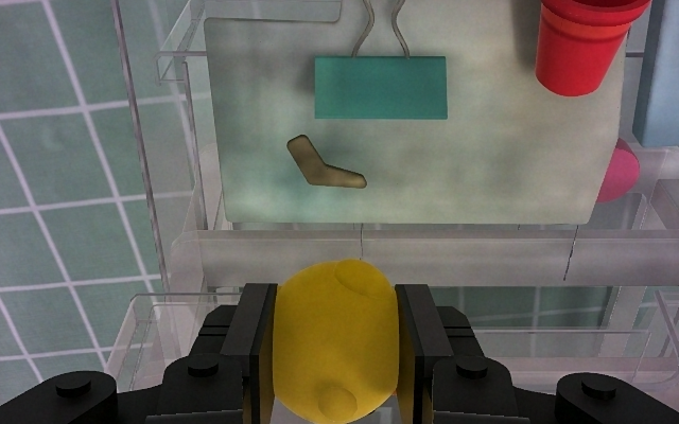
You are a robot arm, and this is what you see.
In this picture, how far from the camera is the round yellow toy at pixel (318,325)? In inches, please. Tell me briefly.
The distance between the lens and the round yellow toy at pixel (318,325) is 5.5 inches.
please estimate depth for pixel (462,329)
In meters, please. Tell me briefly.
In camera coordinates, pixel (462,329) has a depth of 0.140 meters.
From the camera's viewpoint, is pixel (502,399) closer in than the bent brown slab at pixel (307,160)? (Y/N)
Y
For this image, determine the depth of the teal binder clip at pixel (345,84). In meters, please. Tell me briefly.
In camera coordinates, the teal binder clip at pixel (345,84) has a depth of 0.205 meters.
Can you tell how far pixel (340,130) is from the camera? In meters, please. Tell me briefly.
Pixel (340,130) lies at roughly 0.223 meters from the camera.
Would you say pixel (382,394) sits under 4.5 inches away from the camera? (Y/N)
N
